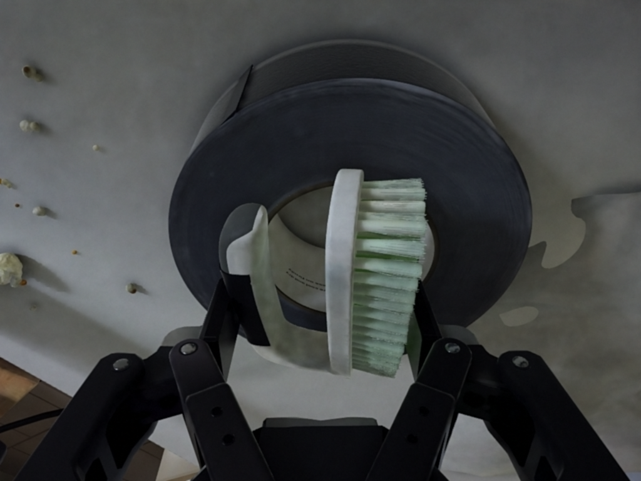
The estimated depth of the point at (207, 405) from the camera is 11 centimeters.
The image puts the point at (19, 39) at a depth of 18 centimeters.
Measured in 3D, the distance from the point at (512, 376) to the point at (127, 209) is 20 centimeters.
The offset in depth of the point at (127, 209) relative to the point at (471, 382) is 11 centimeters.
